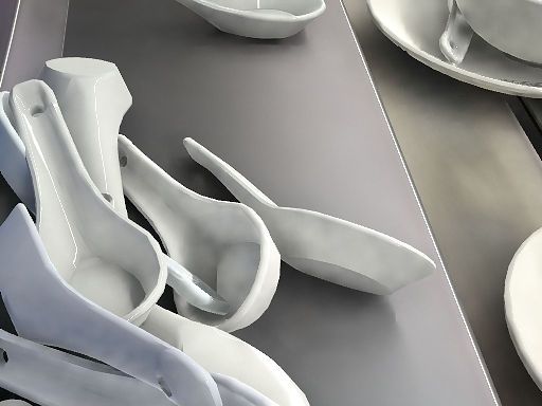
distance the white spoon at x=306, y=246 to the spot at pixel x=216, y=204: 37mm
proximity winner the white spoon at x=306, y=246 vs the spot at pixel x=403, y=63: The white spoon at x=306, y=246
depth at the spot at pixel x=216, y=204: 323mm
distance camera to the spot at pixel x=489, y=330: 356mm
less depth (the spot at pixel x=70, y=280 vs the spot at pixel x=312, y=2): The spot at pixel x=70, y=280
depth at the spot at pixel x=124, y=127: 406mm
